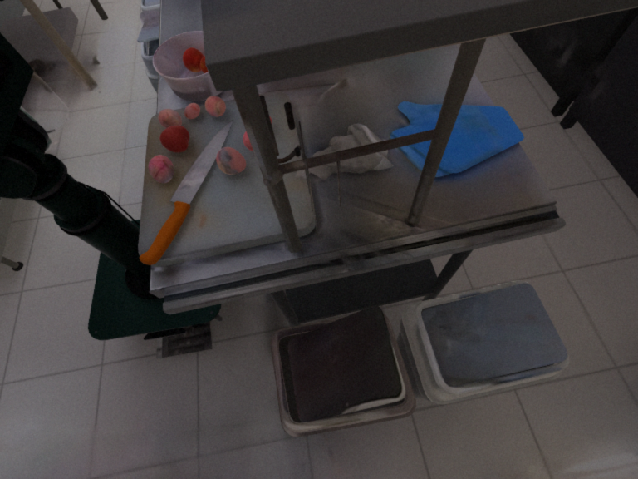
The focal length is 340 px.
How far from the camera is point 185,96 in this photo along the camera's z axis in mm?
849

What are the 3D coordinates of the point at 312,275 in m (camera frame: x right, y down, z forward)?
(-0.011, 0.067, 0.624)

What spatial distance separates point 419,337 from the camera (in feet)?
2.714

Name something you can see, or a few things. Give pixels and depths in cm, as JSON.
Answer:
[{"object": "bin", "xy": [498, 325], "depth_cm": 79.8}, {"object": "red tomato", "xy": [172, 135], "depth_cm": 70.7}, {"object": "pink round produce", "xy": [232, 164], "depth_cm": 67.8}, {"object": "orange handled chef knife", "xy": [193, 185], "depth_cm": 69.4}]

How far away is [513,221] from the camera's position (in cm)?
64.7

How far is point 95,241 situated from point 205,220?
545mm

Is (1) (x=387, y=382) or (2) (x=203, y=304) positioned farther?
(1) (x=387, y=382)

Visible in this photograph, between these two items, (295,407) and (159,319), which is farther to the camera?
(159,319)

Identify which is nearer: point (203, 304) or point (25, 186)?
point (203, 304)

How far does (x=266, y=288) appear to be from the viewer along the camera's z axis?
62.2 cm

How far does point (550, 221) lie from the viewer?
63.6 centimetres

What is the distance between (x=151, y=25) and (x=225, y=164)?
1.196m

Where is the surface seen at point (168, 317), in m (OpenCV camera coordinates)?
(-0.556, 0.287, 1.249)

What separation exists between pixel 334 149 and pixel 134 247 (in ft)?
2.525

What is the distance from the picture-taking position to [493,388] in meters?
0.786

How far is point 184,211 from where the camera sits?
65.8cm

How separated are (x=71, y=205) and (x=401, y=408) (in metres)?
0.944

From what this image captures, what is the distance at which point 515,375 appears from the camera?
2.469 feet
